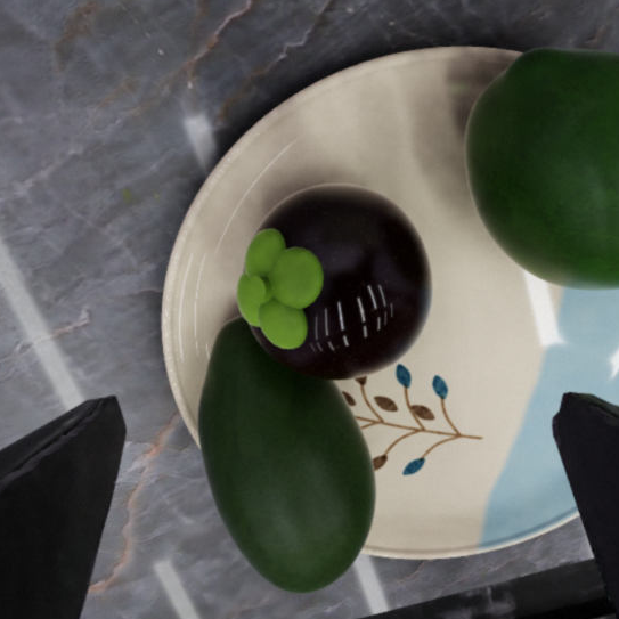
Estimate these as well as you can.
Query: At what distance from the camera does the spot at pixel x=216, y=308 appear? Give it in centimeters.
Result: 23.3
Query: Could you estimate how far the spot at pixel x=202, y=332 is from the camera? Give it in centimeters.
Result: 23.6
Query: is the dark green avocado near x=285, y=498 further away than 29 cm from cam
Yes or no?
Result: no
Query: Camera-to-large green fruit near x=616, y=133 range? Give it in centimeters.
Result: 15.1
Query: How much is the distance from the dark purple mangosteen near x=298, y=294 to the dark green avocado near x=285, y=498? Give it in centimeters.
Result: 7.0
